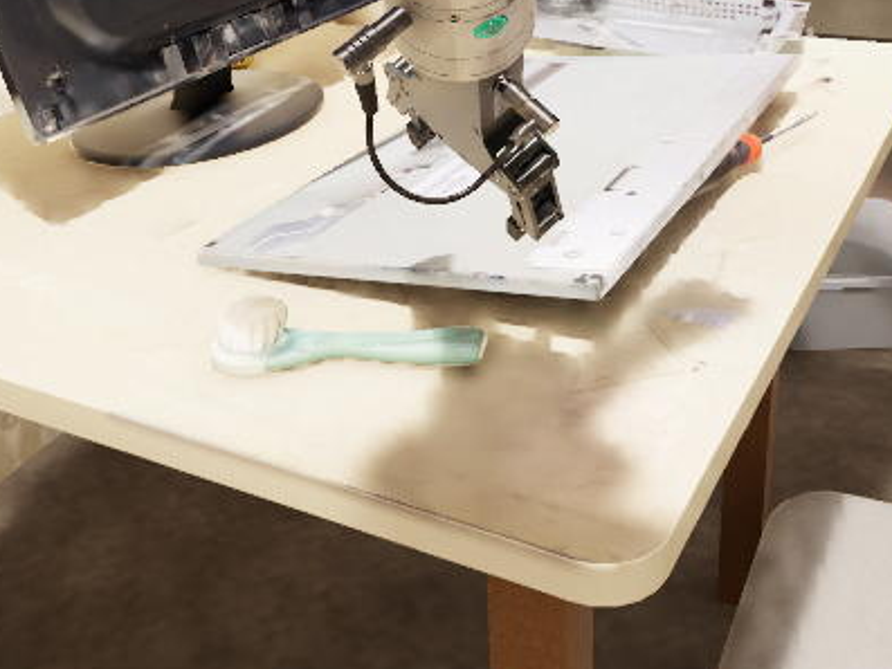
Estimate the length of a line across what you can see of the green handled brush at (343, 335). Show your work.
True size: about 13.8 cm
Endpoints: (217, 335), (487, 335)
Size in the image = 487 - 217 = 270 px
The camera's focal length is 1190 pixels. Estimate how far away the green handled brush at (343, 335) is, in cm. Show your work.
Depth = focal length * true size / size in the image = 1190 * 13.8 / 270 = 60.8 cm
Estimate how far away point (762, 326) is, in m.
0.64
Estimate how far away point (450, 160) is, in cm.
83.5
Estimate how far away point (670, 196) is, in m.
0.71
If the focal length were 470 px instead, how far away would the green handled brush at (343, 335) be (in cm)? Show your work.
Depth = focal length * true size / size in the image = 470 * 13.8 / 270 = 24.0 cm
